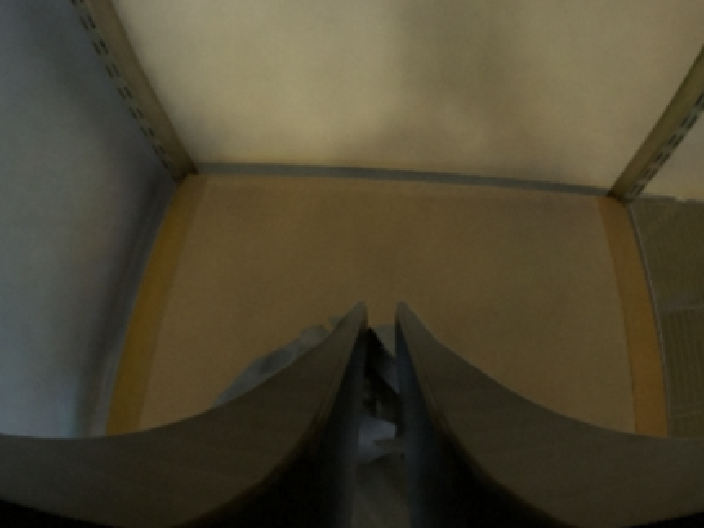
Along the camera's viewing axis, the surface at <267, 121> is 0.416 m out.
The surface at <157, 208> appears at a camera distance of 0.498 m.
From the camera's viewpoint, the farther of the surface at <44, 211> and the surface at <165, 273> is the surface at <165, 273>.
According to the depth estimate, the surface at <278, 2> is 0.273 m from the camera.
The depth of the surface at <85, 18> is 0.243 m.
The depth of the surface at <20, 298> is 0.266 m.
